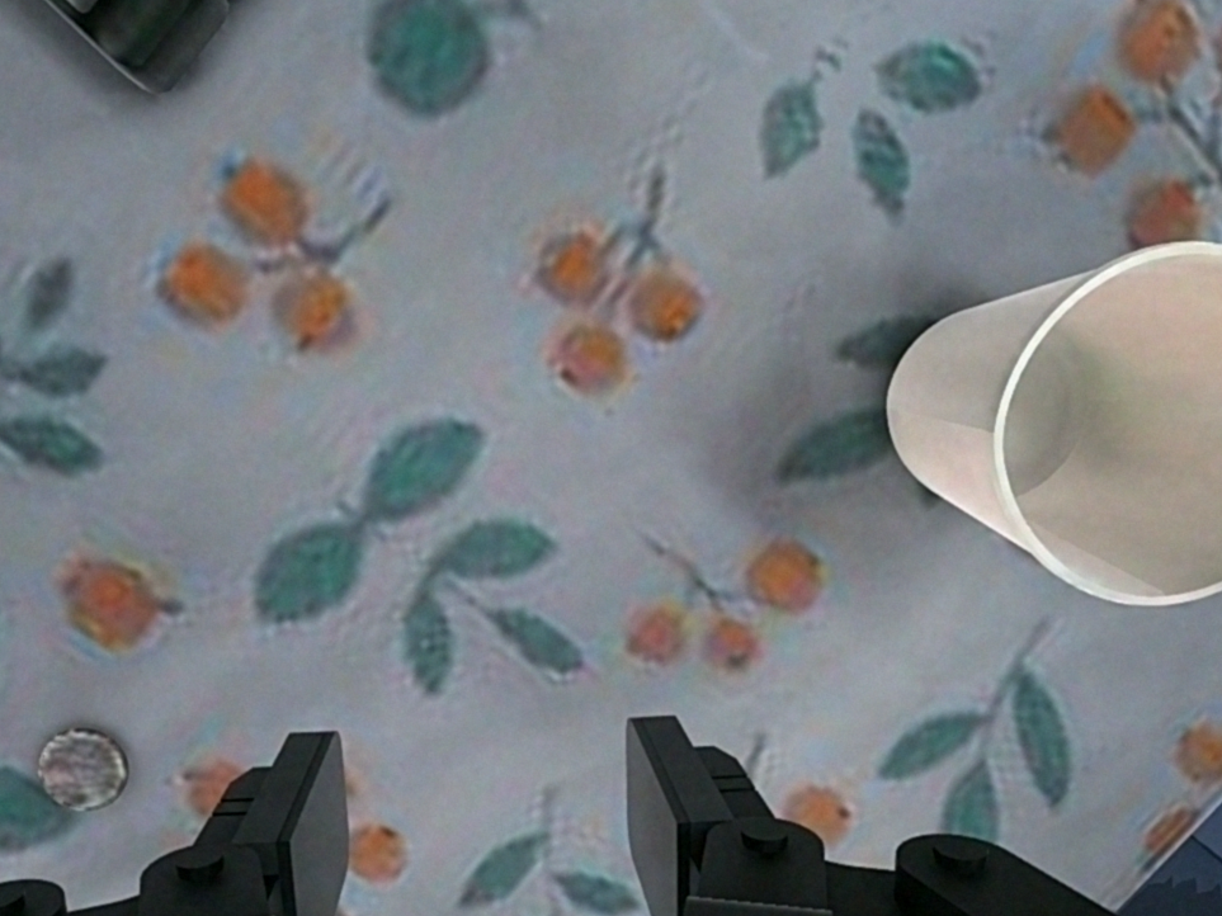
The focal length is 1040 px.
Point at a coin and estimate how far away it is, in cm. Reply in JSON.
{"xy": [84, 780], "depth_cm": 29.9}
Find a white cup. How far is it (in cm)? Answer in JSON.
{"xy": [1156, 406], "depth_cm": 26.2}
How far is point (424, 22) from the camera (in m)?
0.260
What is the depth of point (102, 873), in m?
0.308
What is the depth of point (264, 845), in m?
0.116
